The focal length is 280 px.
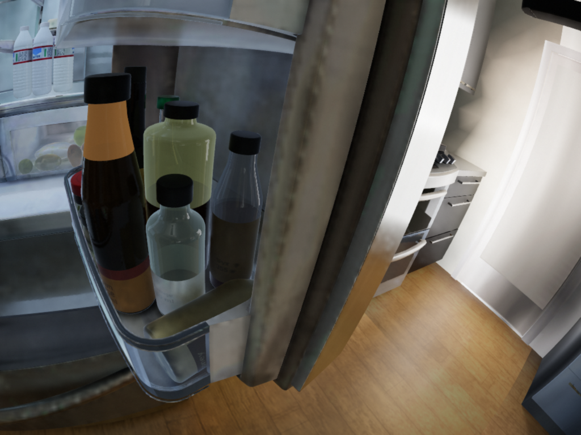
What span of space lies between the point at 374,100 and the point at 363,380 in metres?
1.39

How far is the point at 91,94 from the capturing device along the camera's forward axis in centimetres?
15.3

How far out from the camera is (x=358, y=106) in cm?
12.8

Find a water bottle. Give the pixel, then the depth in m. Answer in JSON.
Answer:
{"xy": [22, 51], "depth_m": 0.402}

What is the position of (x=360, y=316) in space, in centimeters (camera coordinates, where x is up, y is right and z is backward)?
(-10.9, 7.6, -29.0)

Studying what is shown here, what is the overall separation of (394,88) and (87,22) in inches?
5.46

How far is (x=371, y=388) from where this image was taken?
1146mm

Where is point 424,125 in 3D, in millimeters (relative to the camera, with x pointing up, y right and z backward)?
(55, 79, -148)

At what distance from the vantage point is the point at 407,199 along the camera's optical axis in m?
0.19

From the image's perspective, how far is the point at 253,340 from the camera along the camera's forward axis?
0.20 m

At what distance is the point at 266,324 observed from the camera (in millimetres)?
191

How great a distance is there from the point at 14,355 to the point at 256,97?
46.5 centimetres

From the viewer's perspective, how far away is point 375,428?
96.1cm

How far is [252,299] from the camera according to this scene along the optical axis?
18.7 centimetres

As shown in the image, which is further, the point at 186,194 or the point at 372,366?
the point at 372,366

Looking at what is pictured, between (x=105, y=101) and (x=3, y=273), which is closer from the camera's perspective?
(x=105, y=101)

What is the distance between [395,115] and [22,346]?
491mm

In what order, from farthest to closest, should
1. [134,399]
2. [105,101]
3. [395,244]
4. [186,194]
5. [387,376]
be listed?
[387,376] > [134,399] > [395,244] > [186,194] > [105,101]
